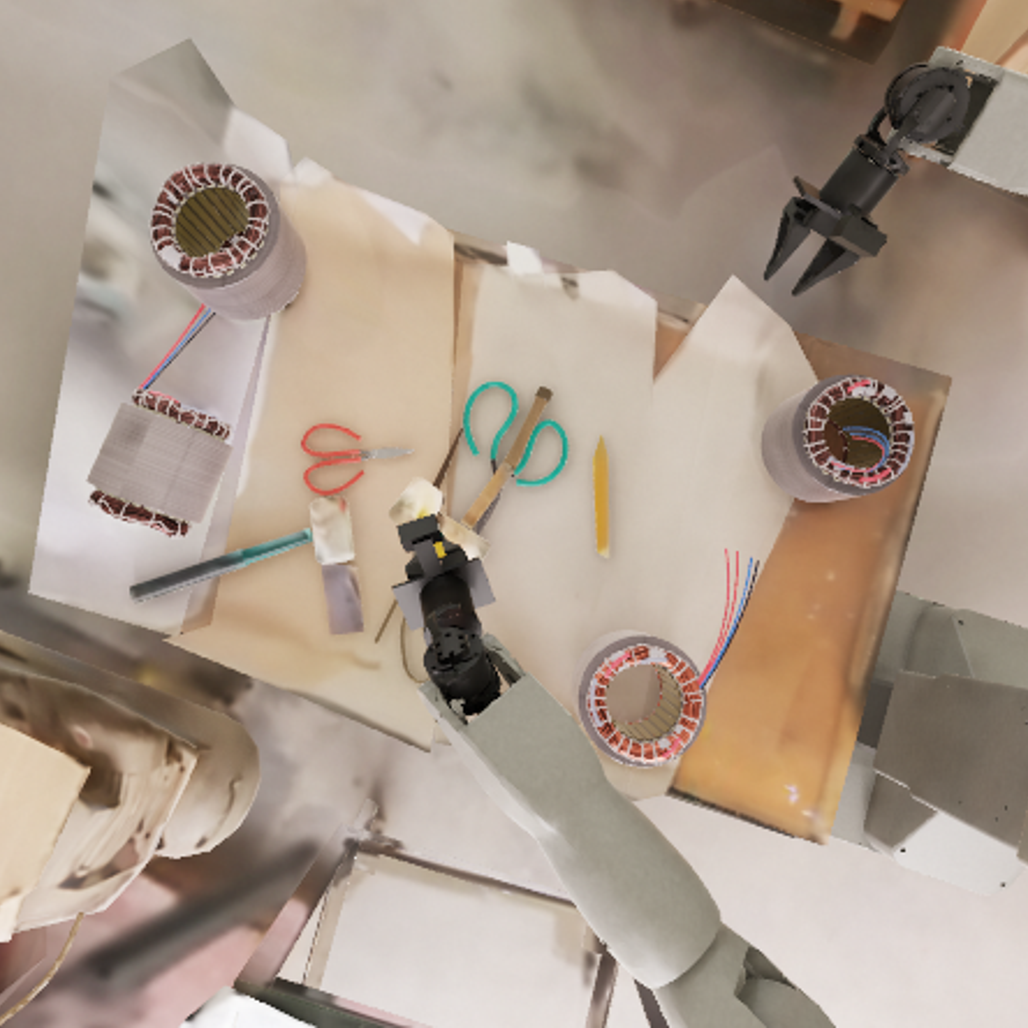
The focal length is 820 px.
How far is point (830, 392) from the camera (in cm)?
95.1
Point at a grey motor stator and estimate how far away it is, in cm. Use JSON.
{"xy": [681, 723], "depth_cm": 90.6}
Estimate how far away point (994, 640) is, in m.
1.499
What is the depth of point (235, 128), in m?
1.180
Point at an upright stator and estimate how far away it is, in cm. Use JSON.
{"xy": [804, 413], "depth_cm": 96.9}
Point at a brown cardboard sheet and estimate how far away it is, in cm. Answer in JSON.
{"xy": [318, 357], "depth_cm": 112.9}
